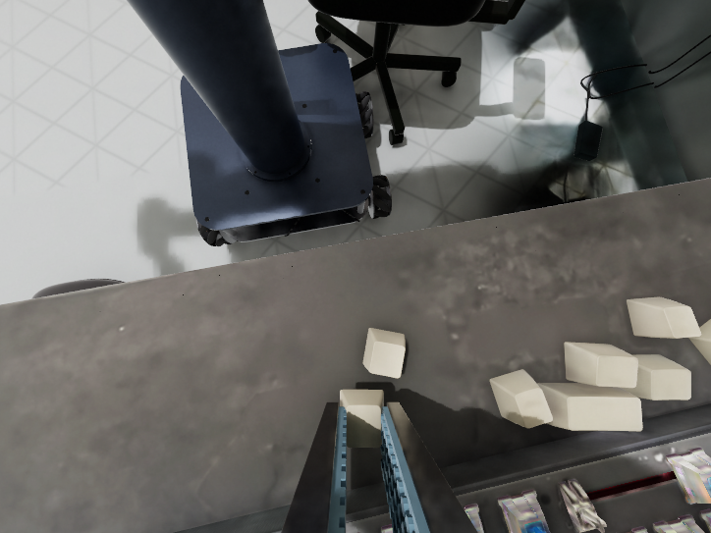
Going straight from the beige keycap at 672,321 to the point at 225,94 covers 509 mm.
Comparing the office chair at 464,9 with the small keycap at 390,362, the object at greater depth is the office chair.
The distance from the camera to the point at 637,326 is 117 mm.
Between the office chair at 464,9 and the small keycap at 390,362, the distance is 780 mm.
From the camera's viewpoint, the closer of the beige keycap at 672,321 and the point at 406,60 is the beige keycap at 672,321.
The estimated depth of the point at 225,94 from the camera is 328 mm.
